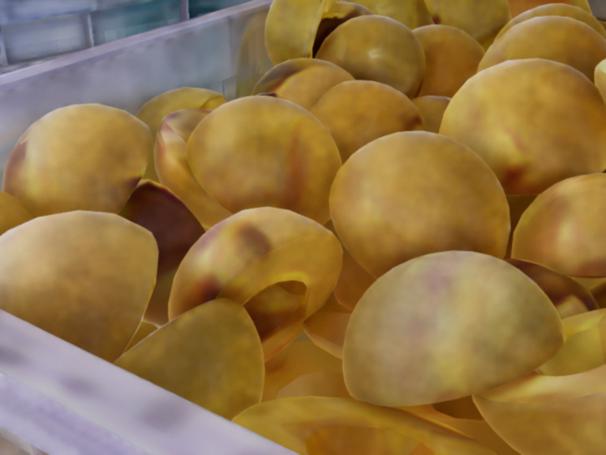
Q: Which of the spot at pixel (529,370) and the spot at pixel (257,84) is at the greater distance from the camera? Reply in plain English.
A: The spot at pixel (257,84) is further away.
Q: Estimate the distance that separates the yellow fruit seen at (410,329) and the spot at pixel (257,84). [inches] Reply in plain English.
A: The distance is about 7.7 inches.
Q: Where along the depth axis is the yellow fruit seen at (410,329), counting from the camera, in inches? Reply in plain English.
A: Depth: 7.0 inches.
Q: What's the camera's distance to the spot at pixel (97,136), in inches? Reply in plain English.
A: Estimated at 9.8 inches.
Q: how far away is the spot at pixel (395,23) from the camera in this shot
[inches] Reply in plain English.
A: About 14.3 inches from the camera.
Q: Guess how far the spot at pixel (296,39) is from the lens. [inches] Reply in plain English.
A: 14.4 inches from the camera.
Q: How far does the spot at pixel (76,435) lie from the point of view of this shot, in inches? Reply in plain English.
A: I'd estimate 4.7 inches.
